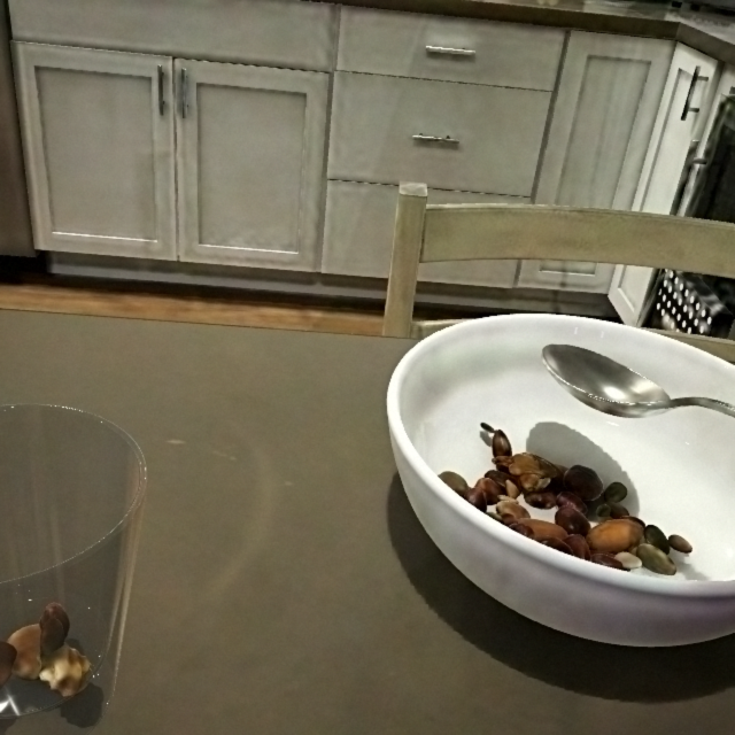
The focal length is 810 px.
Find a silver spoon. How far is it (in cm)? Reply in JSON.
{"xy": [644, 400], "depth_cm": 29.3}
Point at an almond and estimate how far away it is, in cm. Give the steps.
Pixel: (608, 535)
Edges: (588, 533), (688, 542)
Size in pixels = sqrt((688 - 588)^2 + (542 - 533)^2) = 100 px
Physical size ≈ 3.7 cm
Distance from the camera = focal length * physical size / size in pixels = 810 * 3.7 / 100 = 30.0 cm
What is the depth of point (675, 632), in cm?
23.9
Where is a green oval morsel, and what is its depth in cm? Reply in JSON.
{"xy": [652, 558], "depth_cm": 29.7}
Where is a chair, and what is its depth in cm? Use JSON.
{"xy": [694, 254], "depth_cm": 69.5}
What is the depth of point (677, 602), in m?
0.227
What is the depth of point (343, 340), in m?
0.473
